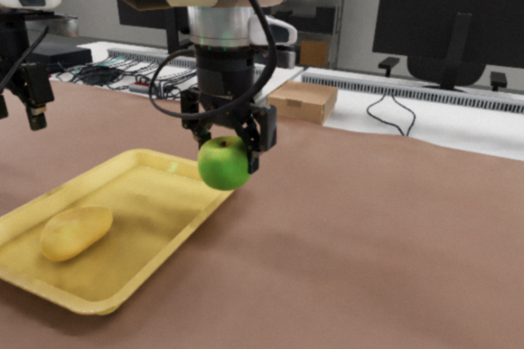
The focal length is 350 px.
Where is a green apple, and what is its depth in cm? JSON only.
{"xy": [228, 156], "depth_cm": 47.3}
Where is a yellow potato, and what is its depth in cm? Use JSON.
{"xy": [78, 221], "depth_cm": 47.1}
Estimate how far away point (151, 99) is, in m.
0.442
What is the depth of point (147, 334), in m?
0.390
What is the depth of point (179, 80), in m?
1.329
